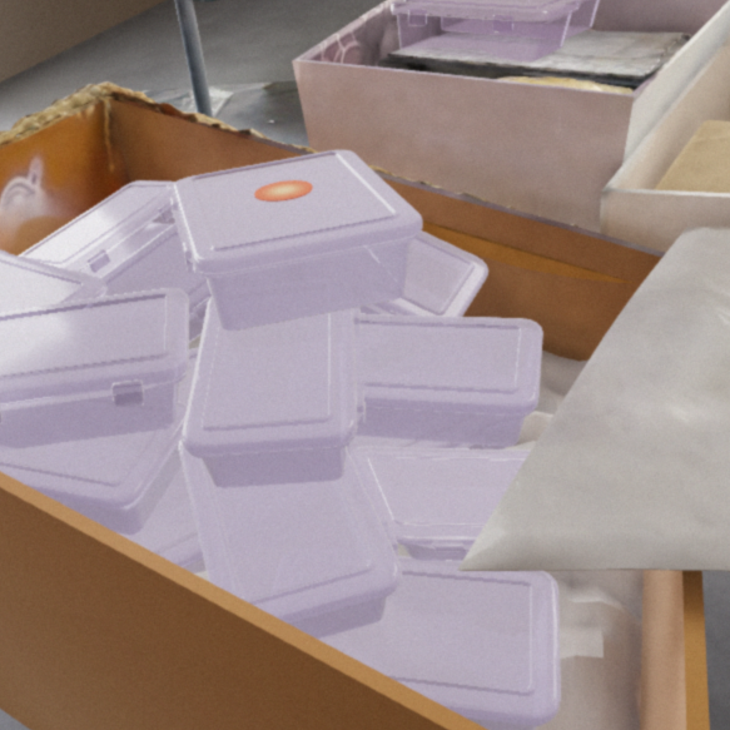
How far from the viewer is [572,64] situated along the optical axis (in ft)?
1.879

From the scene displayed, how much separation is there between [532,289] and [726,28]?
214mm

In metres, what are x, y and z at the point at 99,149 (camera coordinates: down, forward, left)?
(-0.144, 0.568, 0.180)

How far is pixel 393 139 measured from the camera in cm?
54.9

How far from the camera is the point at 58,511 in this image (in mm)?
281

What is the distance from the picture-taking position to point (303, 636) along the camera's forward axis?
0.243 metres

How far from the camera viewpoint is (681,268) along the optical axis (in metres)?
0.387

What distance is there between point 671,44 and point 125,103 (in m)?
0.367

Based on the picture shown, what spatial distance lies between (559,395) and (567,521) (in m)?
0.195

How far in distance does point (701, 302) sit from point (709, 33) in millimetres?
233

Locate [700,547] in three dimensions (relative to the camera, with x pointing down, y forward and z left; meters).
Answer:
(0.056, 0.260, -0.100)

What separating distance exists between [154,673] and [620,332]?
0.235m

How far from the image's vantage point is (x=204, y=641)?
0.274 meters

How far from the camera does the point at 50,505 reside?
28.4cm

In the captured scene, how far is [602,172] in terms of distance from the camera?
0.486m

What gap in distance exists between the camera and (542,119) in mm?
488

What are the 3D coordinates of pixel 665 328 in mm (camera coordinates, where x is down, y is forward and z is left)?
(-13, 356, -119)
